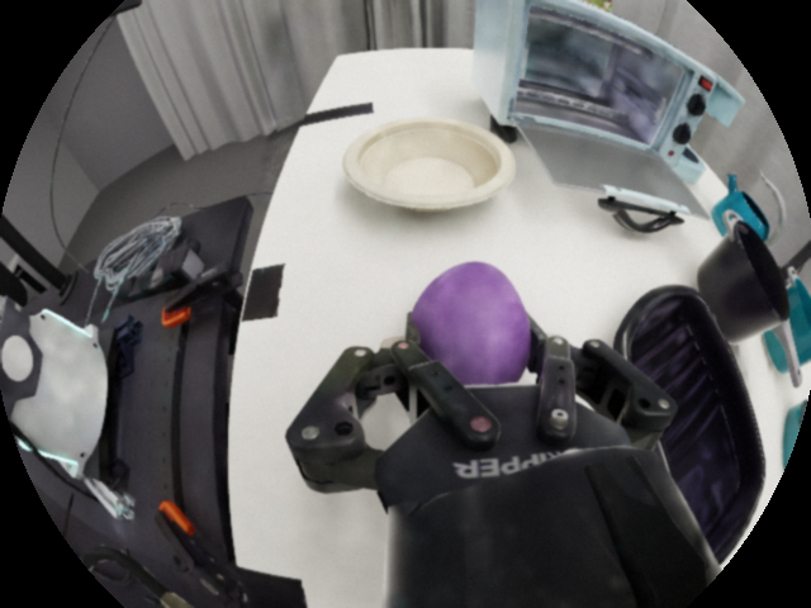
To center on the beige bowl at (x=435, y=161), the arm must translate left.
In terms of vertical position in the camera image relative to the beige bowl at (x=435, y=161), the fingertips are further down.
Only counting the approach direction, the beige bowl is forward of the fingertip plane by 6 inches.
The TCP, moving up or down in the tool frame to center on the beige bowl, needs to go 4 inches up.
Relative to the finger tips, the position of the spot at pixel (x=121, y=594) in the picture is lower.
